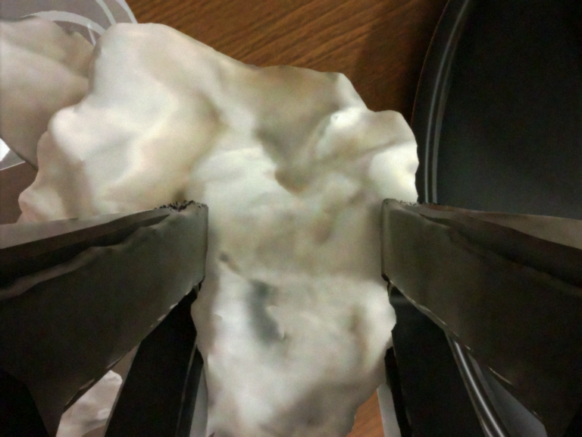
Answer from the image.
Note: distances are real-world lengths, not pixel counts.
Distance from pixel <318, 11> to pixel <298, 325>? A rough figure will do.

8 inches.

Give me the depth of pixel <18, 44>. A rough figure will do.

4 inches.

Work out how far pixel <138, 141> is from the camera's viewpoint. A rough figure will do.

3 inches.

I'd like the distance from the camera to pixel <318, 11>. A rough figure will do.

10 inches.

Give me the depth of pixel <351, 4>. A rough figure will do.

10 inches.

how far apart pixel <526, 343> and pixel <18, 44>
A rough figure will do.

4 inches.

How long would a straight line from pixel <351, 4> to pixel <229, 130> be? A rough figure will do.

8 inches.

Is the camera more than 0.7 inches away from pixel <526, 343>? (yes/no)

Yes.

